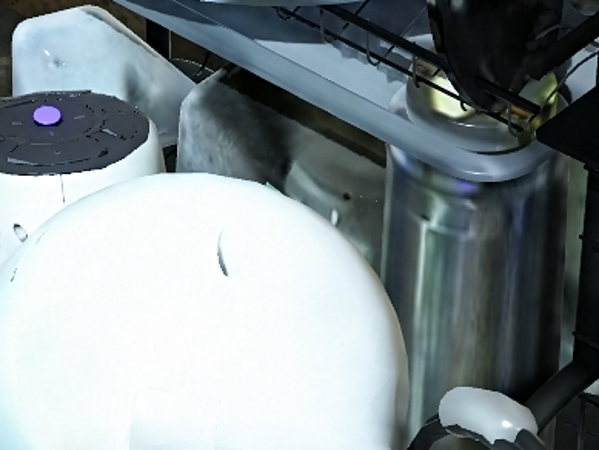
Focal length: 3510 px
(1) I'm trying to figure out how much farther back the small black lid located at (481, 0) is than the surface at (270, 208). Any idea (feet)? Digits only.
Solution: 1.9
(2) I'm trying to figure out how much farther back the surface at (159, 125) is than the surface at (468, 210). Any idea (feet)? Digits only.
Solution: 0.8
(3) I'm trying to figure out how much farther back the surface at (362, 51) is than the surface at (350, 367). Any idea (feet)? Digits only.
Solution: 2.1
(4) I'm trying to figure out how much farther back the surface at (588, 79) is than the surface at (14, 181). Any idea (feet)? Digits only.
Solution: 1.0
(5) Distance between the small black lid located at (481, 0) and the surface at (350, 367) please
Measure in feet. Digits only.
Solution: 2.0
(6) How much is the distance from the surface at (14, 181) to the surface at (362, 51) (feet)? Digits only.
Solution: 1.0
